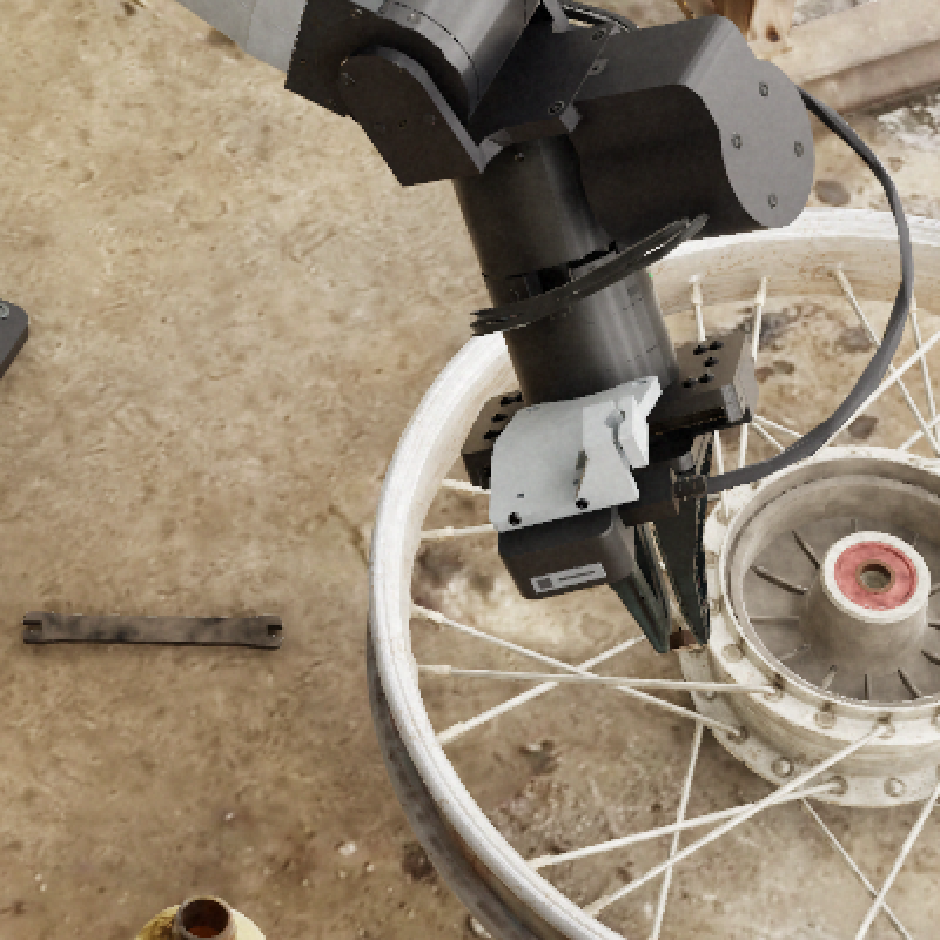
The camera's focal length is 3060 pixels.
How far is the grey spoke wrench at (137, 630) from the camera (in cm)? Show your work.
True span ≈ 10.0 cm
Endpoints: (40, 628), (267, 633)
Span in pixels = √((267 − 40)² + (633 − 628)²) = 227 px
Distance from the camera = focal length × true span ÷ span in pixels = 3060 × 10.0 ÷ 227 = 134.8 cm
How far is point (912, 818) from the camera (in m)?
1.31
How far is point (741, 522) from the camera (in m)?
1.30
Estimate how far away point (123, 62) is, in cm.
156.2
